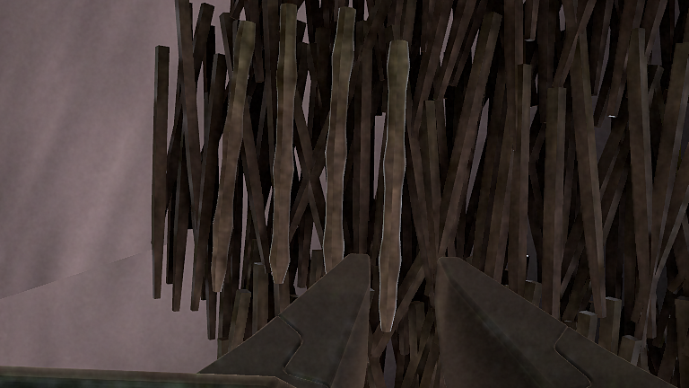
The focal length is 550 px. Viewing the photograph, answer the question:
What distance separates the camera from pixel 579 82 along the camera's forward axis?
0.498 feet

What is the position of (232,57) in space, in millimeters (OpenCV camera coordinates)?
(-36, -44, 175)

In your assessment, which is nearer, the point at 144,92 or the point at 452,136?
the point at 452,136

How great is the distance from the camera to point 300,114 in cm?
17.2

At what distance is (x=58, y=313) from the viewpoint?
0.767 feet

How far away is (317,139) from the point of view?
177mm

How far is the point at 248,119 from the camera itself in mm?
176

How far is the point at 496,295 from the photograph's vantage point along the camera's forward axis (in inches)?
3.34

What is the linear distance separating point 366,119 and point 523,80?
4.6 centimetres

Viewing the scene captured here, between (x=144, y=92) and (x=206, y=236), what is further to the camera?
(x=144, y=92)

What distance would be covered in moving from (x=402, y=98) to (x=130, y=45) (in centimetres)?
12.6

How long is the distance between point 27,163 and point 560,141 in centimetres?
20.7

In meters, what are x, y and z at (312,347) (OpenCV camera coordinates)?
(-0.004, 0.018, 0.065)

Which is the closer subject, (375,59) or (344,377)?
(344,377)

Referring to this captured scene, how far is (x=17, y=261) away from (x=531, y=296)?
8.35 inches

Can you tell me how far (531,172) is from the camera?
168 millimetres

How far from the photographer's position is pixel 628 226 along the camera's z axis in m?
0.157
